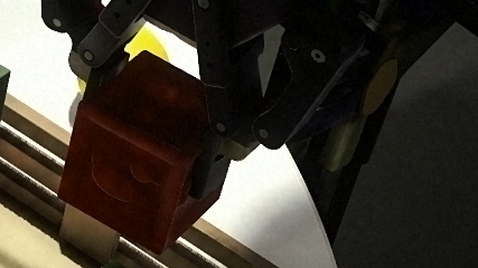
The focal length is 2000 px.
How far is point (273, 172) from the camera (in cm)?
105.3
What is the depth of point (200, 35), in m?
0.780
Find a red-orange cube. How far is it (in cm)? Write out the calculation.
Location: (136, 150)
Edges: (105, 225), (192, 75)
Size in the image = √((192 - 105)² + (225 - 75)²) = 173 px
Physical size ≈ 7.4 cm
Distance = focal length · physical size / size in the image = 2000 · 7.4 / 173 = 85.5 cm
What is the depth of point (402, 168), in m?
2.319
